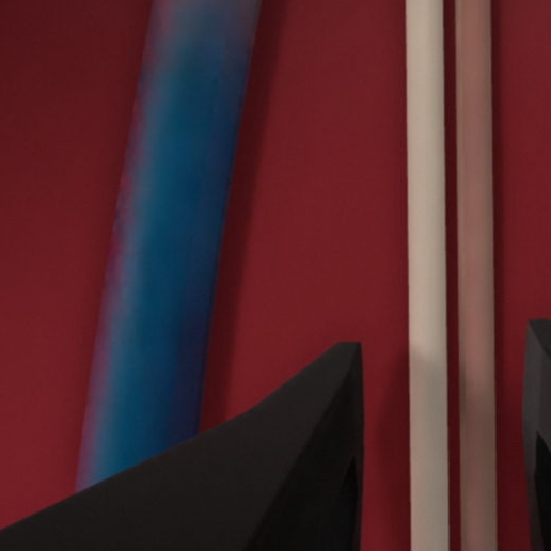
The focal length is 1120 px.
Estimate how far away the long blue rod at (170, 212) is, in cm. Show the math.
Physical size ~ 1.3 cm
Edges: (116, 205), (225, 221)
Size in pixels = sqrt((225 - 116)**2 + (221 - 205)**2) = 110 px
Depth = focal length * physical size / size in pixels = 1120 * 1.3 / 110 = 13.2 cm
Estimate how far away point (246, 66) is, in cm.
14.0
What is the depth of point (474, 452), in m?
0.140
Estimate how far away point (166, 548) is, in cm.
6.4
